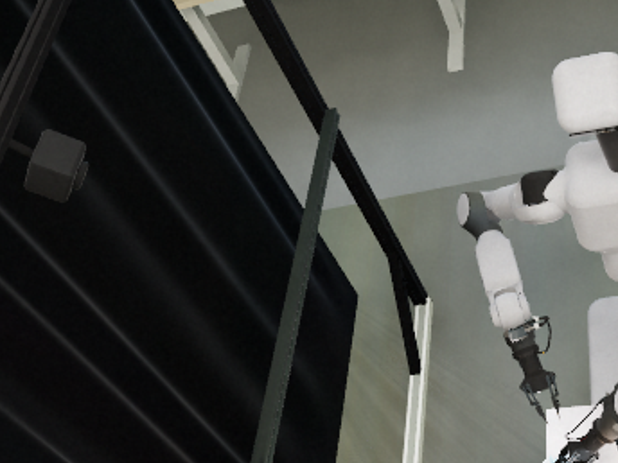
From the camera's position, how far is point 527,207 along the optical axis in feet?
7.277

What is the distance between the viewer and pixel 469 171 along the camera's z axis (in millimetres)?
3972

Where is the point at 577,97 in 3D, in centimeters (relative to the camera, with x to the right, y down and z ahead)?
(54.0, -27.1, 188.5)

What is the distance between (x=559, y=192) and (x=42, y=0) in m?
1.172

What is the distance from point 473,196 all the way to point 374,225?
739 mm

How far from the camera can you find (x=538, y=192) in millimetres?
2195

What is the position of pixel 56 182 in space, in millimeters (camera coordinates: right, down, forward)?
(-399, -77, 1569)

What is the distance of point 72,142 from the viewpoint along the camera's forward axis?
5.219 ft

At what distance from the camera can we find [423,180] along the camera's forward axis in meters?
4.051

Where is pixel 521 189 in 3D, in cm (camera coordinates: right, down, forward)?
(50.8, -10.2, 223.9)

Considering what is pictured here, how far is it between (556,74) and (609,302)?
1.281 meters

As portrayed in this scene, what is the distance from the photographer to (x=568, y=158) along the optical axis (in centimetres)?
220.5

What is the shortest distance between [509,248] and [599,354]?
0.684 m

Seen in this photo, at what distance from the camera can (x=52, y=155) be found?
1563mm

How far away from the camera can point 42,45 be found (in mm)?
1698

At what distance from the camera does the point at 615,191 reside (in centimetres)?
208.6
